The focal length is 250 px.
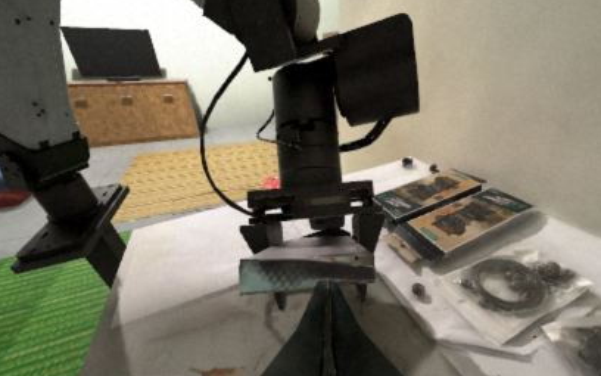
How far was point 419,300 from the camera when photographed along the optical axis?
0.24 m

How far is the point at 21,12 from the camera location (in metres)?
0.28

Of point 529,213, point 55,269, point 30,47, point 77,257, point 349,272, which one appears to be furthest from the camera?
point 55,269

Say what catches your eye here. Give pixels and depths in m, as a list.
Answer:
- bag (514, 294): 0.219 m

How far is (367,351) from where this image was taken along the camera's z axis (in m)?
0.05

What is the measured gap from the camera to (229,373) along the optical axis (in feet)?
0.70

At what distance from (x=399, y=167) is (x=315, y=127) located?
38.2cm

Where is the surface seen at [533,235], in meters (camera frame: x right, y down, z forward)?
(0.319, 0.064, 0.297)

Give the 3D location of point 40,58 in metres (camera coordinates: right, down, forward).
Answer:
(-0.272, -0.136, 0.307)

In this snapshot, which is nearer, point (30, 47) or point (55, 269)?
point (30, 47)

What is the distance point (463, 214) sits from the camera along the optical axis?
0.33 meters

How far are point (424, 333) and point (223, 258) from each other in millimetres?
258

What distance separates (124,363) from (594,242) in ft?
1.77

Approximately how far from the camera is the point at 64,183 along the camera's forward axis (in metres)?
0.41

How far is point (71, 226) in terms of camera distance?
1.359 ft

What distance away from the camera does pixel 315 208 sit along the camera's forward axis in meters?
0.19

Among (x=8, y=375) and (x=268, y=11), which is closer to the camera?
(x=268, y=11)

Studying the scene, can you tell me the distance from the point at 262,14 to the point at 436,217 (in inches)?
12.31
